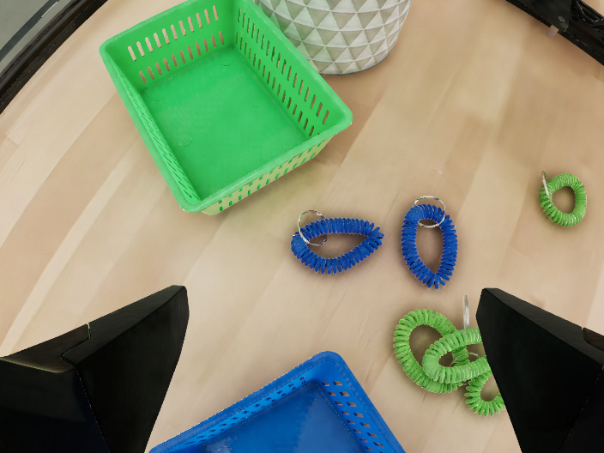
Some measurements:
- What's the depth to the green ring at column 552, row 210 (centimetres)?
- 28.1 cm.
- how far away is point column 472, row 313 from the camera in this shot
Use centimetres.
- 26.4 cm.
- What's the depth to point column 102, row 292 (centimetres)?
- 25.3 cm.
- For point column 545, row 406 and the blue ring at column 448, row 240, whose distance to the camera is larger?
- The blue ring at column 448, row 240.
